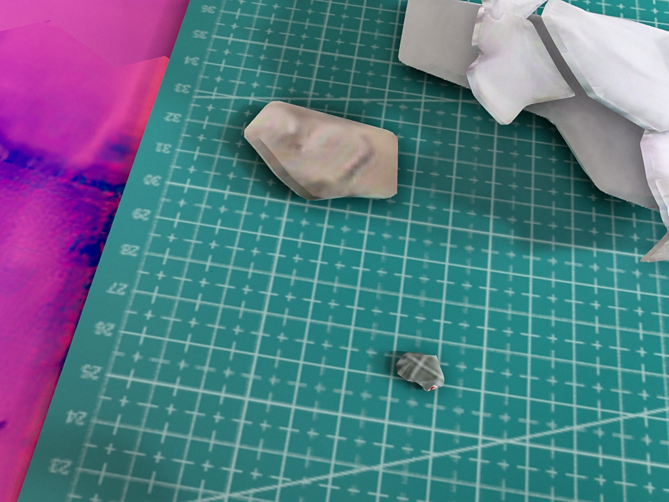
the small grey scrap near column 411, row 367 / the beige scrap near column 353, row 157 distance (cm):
5.2
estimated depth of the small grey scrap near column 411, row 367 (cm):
15.7
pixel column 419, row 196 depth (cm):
18.1
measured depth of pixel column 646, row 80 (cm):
16.3
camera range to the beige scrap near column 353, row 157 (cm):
17.5
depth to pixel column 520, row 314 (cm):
16.7
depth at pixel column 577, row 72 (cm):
16.1
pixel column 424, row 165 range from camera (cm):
18.6
